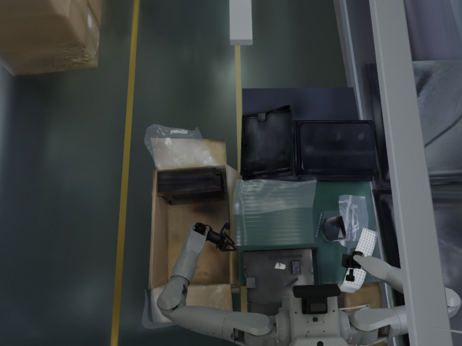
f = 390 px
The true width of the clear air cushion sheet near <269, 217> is 0.47 metres.
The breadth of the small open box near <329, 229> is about 0.13 metres.
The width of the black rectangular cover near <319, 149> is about 0.47 metres.
